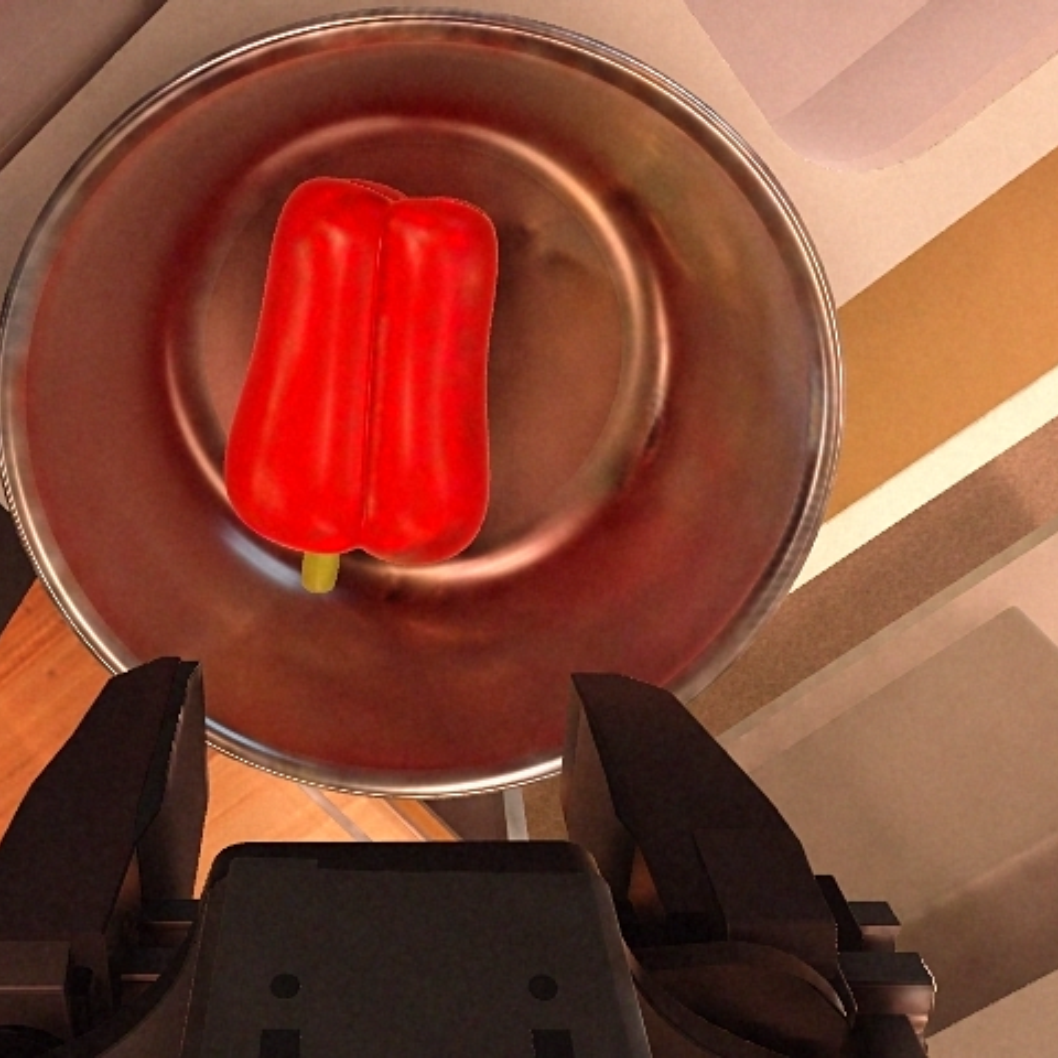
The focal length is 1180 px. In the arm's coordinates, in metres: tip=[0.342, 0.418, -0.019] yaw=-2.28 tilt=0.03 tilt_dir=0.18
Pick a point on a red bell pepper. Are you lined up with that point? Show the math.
Red bell pepper: pixel (373, 322)
Spot straight below the gripper: (394, 517)
Gap right in the picture ≈ -0.002 m
Gap up in the picture ≈ 0.046 m
Picture right, in the arm's axes = (cos(yaw), sin(yaw)) = (cos(-2.28), sin(-2.28)) = (-0.651, -0.759)
Picture up, in the arm's axes = (-sin(yaw), cos(yaw)) = (0.759, -0.651)
Move = gap right × picture right + gap up × picture up = -0.002 × (-0.651, -0.759) + 0.046 × (0.759, -0.651) = (0.036, -0.028) m
Goal = tip + move = (0.342, 0.418) + (0.036, -0.028) = (0.378, 0.390) m
Length of the move = √(0.036² + (-0.028)²) = 0.046 m
Lined up (within 0.02 m)? 0.046 ≥ 0.02, so no
